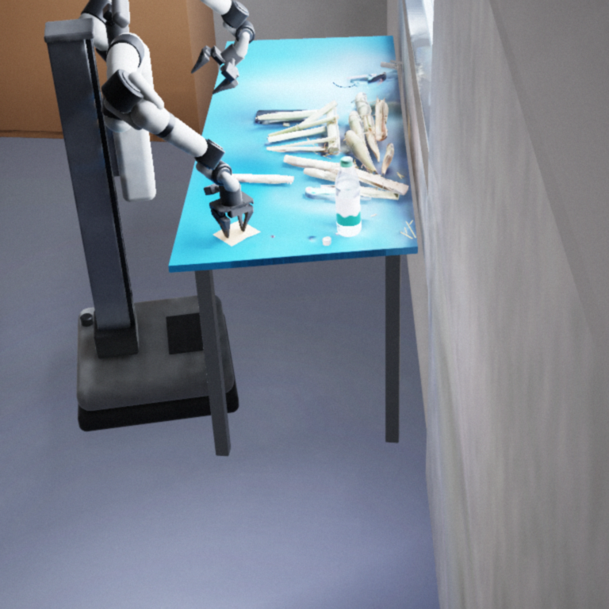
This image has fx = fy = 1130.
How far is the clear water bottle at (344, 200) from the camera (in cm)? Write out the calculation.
True size ≈ 6.3 cm
Edges: (335, 201), (359, 200)
Apparent size = sqrt((359 - 335)^2 + (201 - 200)^2) = 24 px
Depth = focal length * true size / apparent size = 1130 * 6.3 / 24 = 296.6 cm
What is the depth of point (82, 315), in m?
3.63
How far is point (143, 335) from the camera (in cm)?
357.7
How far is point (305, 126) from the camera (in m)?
3.44
